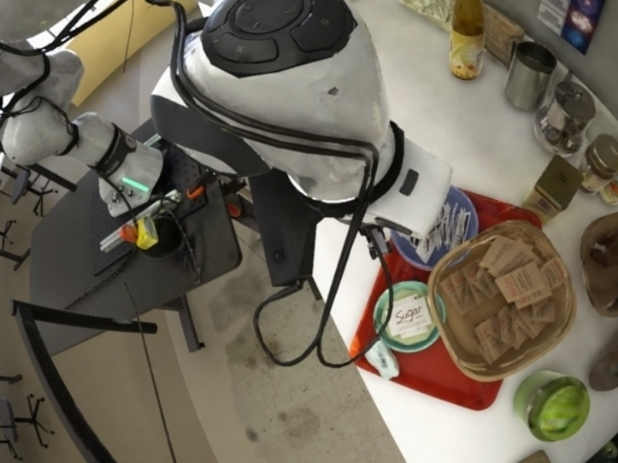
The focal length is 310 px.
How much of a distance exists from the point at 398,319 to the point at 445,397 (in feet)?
0.529

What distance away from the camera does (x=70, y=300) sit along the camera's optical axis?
77.4 centimetres

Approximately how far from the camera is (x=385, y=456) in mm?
1135

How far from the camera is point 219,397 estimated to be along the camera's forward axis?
1481 mm

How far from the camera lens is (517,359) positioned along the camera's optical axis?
1.128 ft

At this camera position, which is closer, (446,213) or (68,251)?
(446,213)

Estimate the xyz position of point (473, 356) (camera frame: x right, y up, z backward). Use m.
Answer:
(0.260, -0.208, -0.415)

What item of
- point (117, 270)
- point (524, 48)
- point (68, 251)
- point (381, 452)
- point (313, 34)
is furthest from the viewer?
point (381, 452)

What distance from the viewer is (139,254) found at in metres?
0.704

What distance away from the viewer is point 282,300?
1528 millimetres

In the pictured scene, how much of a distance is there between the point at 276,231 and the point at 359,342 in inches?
11.90

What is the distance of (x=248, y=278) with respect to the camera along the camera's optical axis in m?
1.626

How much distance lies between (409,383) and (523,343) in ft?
0.636

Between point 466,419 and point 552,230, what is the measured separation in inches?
14.32

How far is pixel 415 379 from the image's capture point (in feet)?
1.444

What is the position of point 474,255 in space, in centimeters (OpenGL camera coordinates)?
(26.9, -4.5, -44.6)

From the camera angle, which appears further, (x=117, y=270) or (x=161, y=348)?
(x=161, y=348)
